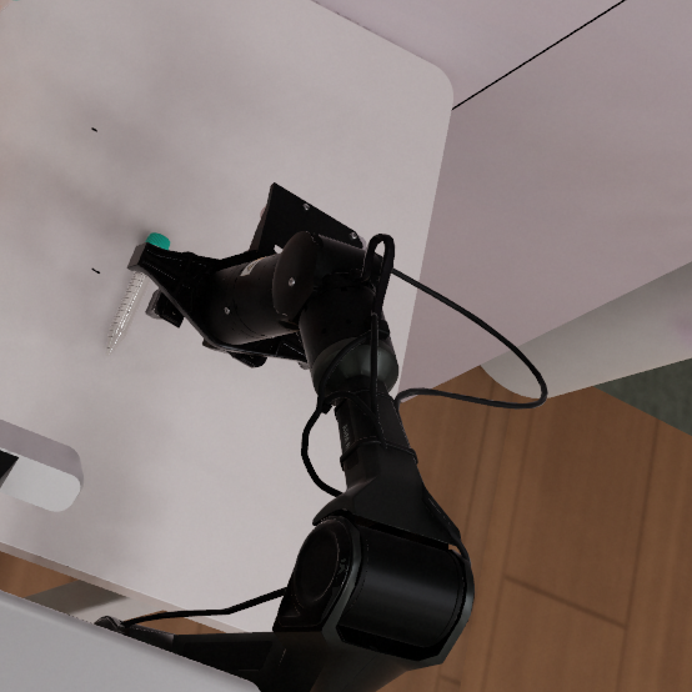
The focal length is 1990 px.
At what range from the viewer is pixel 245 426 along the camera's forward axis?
1709mm

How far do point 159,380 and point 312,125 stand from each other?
1.003 ft

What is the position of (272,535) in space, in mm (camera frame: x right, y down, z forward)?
(-62, 162, 1698)

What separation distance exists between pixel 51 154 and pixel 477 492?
1257 mm

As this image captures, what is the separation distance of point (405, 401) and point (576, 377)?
23.8 cm

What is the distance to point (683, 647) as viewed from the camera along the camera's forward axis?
293.0cm

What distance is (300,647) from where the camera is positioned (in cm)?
118.9

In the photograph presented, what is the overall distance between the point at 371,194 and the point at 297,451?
267mm

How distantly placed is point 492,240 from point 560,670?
796 millimetres

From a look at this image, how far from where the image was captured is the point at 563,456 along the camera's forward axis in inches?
113.78

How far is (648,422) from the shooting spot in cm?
299.8

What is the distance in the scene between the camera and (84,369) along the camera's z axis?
64.39 inches

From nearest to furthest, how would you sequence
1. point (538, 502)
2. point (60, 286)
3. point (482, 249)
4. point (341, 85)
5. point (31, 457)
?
1. point (31, 457)
2. point (60, 286)
3. point (341, 85)
4. point (482, 249)
5. point (538, 502)

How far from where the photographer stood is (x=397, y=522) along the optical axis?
1181mm

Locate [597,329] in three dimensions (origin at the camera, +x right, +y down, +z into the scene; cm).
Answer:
(33.1, -2.2, 262.2)

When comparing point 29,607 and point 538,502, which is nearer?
point 29,607

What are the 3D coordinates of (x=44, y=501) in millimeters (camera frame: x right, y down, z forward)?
(-156, 81, 1028)

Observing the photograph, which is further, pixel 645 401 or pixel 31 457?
pixel 645 401

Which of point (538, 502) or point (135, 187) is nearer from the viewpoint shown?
point (135, 187)

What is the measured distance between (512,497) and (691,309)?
463 millimetres

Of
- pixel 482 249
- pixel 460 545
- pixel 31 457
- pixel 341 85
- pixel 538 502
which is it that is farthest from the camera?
pixel 538 502

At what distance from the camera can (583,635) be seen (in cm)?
283.1

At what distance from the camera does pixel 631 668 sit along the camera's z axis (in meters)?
2.865
